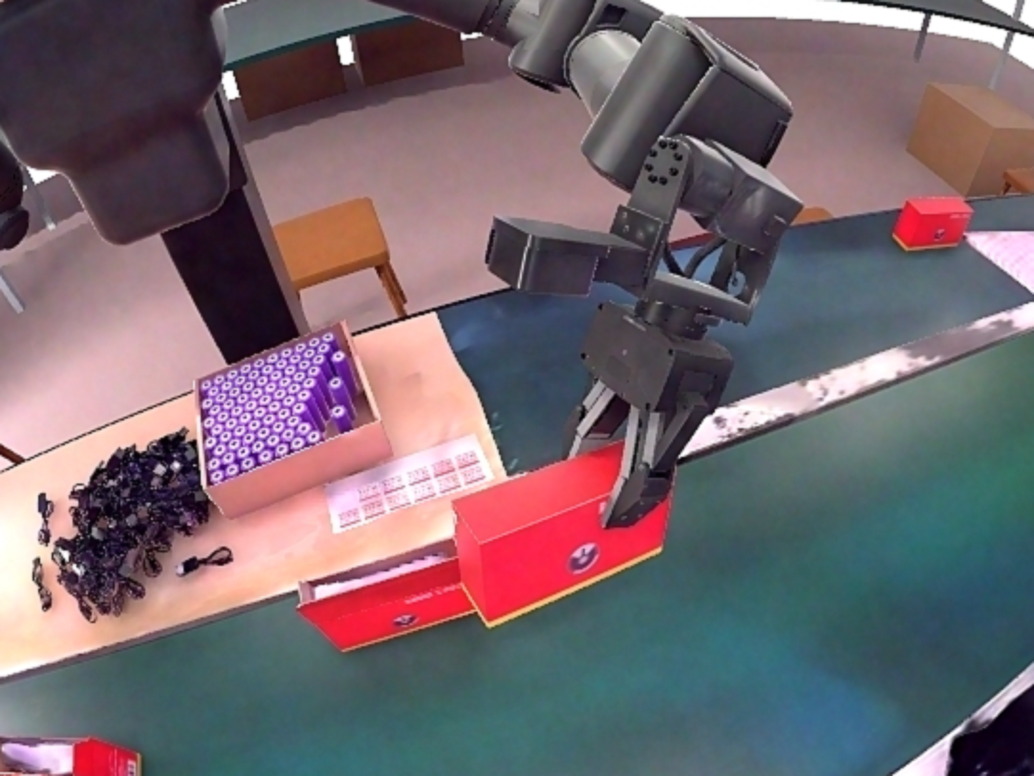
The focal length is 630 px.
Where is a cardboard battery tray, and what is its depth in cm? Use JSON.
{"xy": [377, 448], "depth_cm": 68.6}
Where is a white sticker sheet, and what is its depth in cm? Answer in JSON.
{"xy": [434, 478], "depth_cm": 68.8}
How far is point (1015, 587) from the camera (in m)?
0.582
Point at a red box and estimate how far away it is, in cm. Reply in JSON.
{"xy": [559, 543], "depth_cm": 39.8}
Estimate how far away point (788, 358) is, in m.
0.779
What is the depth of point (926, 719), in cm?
51.4
